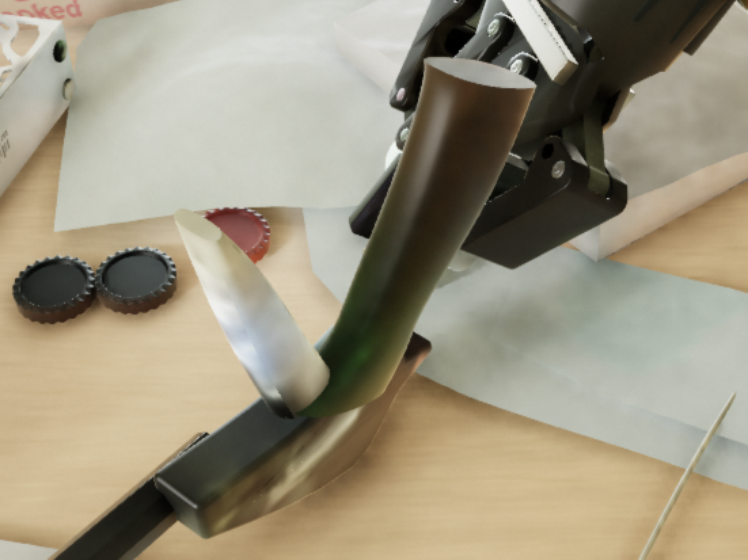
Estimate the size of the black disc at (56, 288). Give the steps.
True span ≈ 3.1 cm
Edge pixels: (12, 295), (94, 283)
Apparent span = √((94 - 12)² + (295 - 283)²) = 83 px
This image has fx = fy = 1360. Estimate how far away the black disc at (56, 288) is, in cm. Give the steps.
Depth = focal length × true span / apparent span = 1360 × 3.1 / 83 = 50.8 cm
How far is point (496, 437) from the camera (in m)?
0.47
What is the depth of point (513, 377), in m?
0.48
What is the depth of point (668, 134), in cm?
55.1
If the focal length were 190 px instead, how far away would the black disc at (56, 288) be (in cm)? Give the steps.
Depth = focal length × true span / apparent span = 190 × 3.1 / 83 = 7.1 cm
